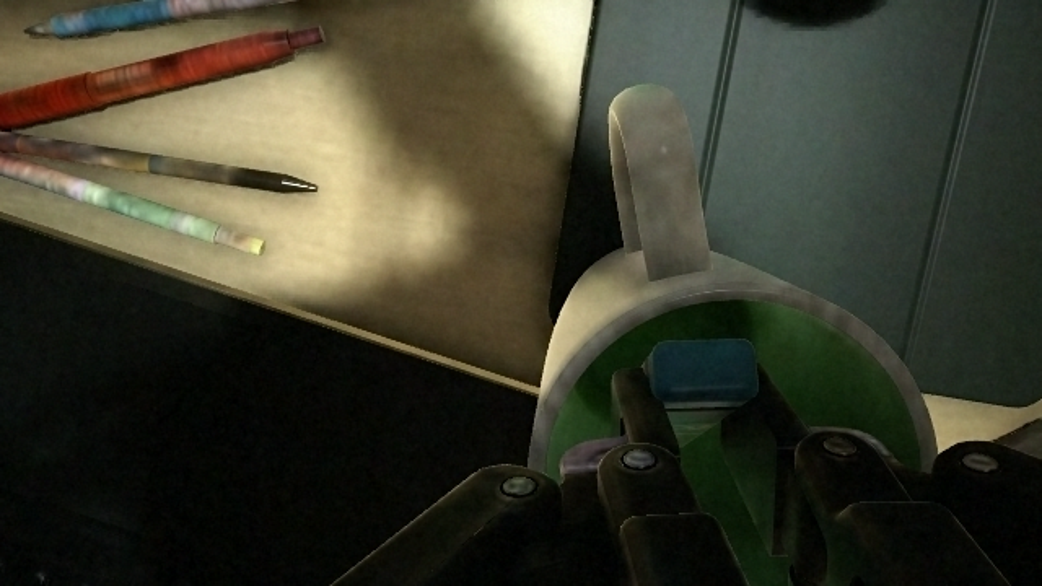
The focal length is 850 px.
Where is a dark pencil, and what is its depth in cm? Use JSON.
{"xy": [163, 161], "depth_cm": 32.9}
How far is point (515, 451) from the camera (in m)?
0.331
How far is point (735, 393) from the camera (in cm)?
14.8
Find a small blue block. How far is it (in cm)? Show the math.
Position in the image: (676, 368)
Edges: (659, 400), (755, 352)
Size in the image = sqrt((755 - 659)^2 + (400 - 352)^2) = 107 px
True size: about 1.9 cm
Distance from the camera = focal length * true size / size in the image = 850 * 1.9 / 107 = 15.1 cm
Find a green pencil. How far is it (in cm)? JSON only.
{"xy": [67, 184], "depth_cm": 33.0}
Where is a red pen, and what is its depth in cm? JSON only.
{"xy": [248, 46], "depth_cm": 31.6}
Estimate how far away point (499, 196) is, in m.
0.332
